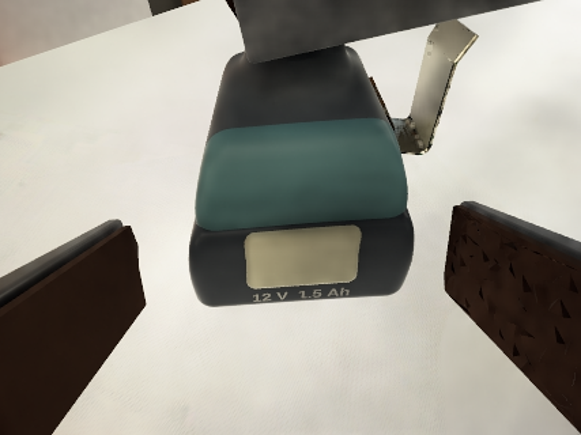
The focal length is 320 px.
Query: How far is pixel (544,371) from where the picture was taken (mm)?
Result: Close to 57 mm.
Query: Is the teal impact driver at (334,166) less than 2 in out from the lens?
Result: No
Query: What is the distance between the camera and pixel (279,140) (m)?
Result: Roughly 0.076 m.
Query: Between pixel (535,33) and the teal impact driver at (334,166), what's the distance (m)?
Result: My estimate is 0.561 m.
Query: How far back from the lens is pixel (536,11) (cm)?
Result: Estimated at 49.9 cm.
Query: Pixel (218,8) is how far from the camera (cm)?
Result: 41.6 cm.
